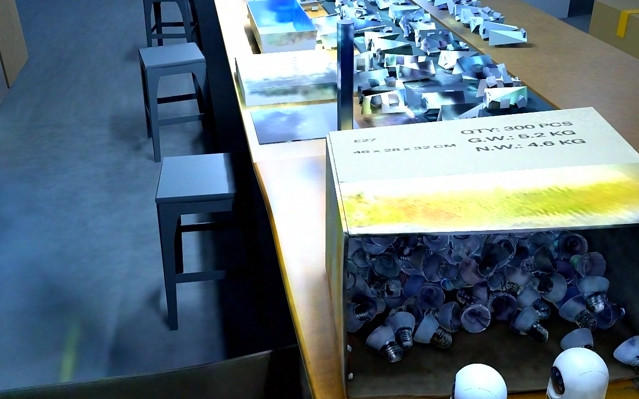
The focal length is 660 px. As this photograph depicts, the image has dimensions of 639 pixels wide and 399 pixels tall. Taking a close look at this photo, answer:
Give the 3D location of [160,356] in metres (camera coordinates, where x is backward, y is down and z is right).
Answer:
(-1.995, 0.476, -0.480)

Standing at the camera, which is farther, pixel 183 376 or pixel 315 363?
pixel 183 376

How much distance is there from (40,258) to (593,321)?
2.050m

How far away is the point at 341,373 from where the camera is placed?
0.957 m

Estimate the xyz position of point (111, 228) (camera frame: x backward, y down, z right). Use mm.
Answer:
(-2638, 116, -829)

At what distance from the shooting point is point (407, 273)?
3.662 ft

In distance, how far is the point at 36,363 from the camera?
1.977m

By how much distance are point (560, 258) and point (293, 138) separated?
0.781m

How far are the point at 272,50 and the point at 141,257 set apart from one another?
2.982 feet

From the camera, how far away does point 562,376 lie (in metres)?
0.833

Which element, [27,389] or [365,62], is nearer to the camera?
[27,389]

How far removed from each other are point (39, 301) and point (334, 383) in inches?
63.25

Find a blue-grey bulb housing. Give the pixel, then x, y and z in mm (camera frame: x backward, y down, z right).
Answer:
[578, 313], at (-1031, 177, 400)

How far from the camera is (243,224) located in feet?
6.422

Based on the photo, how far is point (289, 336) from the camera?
2065mm

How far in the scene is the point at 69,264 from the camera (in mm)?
2426

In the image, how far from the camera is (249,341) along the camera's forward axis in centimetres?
204.7

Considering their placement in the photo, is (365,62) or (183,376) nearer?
(183,376)
